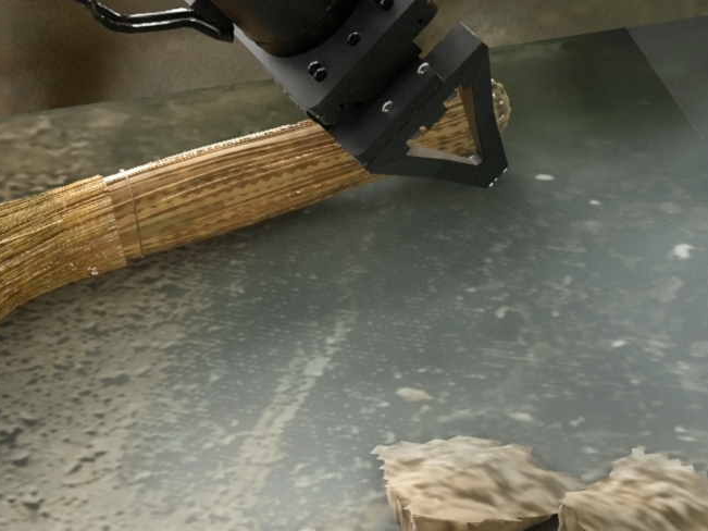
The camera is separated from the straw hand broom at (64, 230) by 0.767 metres.
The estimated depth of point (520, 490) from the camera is 0.664 metres.
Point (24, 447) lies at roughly 0.711 metres from the camera.
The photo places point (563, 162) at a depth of 0.851 metres.
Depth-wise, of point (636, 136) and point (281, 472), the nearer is point (281, 472).
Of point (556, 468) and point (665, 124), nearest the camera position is point (556, 468).
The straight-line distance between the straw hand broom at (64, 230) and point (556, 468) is 0.224 metres.
